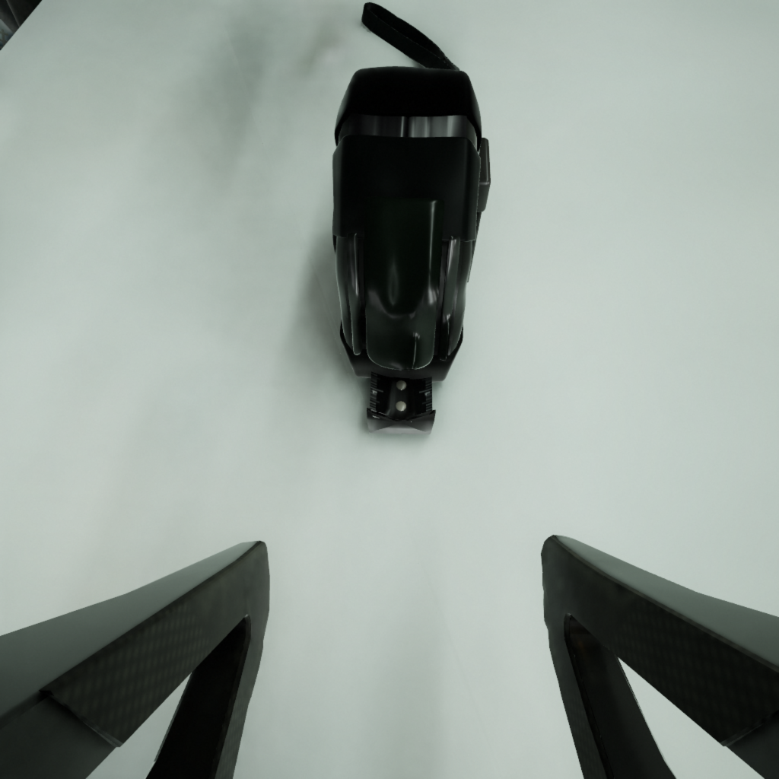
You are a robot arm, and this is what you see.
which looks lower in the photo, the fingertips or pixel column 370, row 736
pixel column 370, row 736
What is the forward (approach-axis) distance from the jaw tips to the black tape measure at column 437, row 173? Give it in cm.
6.5
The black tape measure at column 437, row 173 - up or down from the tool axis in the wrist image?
up
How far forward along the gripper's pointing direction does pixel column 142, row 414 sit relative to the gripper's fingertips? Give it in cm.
9.8
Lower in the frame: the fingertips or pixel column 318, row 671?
pixel column 318, row 671
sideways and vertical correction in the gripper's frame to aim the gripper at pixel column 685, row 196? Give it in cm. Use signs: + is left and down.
-13.5, -7.8
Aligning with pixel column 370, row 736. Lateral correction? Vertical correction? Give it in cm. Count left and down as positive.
0.8, 7.4
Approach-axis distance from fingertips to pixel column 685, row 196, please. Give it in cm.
17.3
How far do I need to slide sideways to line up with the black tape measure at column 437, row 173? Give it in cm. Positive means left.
-1.0
